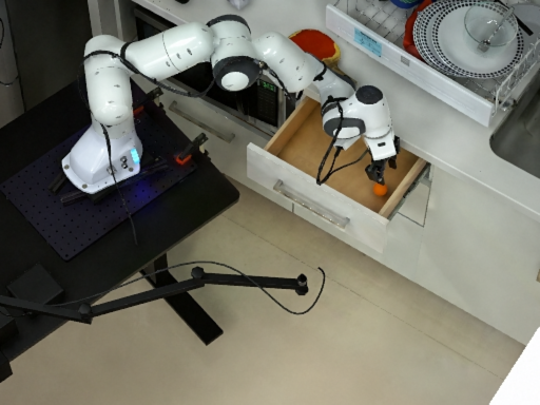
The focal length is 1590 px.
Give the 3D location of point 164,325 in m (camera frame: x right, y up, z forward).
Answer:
(-0.338, -0.392, 5.068)

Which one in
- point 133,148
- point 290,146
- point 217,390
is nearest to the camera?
point 133,148

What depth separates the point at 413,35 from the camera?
448.2 cm

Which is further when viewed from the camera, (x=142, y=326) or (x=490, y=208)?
(x=142, y=326)

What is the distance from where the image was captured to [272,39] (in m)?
3.972

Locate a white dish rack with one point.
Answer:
[460, 98]

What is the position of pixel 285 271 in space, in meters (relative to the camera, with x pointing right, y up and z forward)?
(0.050, -0.225, 5.170)

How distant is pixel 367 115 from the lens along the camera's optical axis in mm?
4166

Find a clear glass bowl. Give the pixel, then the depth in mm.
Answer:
[484,13], 4480 mm

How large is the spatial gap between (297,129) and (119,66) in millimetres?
774

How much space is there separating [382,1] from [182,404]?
4.533 ft

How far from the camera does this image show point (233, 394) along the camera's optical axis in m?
4.944

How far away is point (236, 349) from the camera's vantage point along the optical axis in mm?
5025

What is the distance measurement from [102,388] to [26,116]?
981 mm

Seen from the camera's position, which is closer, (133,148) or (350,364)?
(133,148)

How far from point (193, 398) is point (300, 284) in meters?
1.372

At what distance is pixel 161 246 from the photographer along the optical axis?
166.83 inches

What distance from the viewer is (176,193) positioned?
14.178ft

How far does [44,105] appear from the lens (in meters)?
4.459
